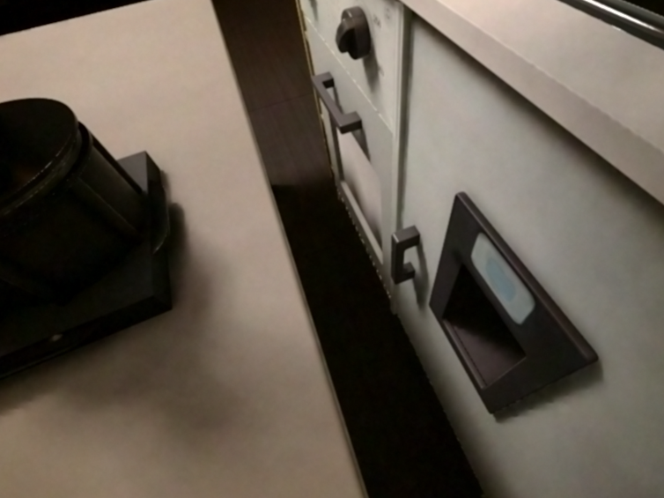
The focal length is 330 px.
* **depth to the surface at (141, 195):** 23.5 centimeters
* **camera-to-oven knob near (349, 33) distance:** 24.5 centimeters
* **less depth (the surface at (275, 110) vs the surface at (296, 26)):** The surface at (275, 110)
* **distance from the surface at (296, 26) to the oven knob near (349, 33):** 135.9 centimeters
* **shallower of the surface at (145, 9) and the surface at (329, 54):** The surface at (329, 54)
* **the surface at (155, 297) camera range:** 19.3 centimeters
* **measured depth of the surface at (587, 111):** 9.2 centimeters
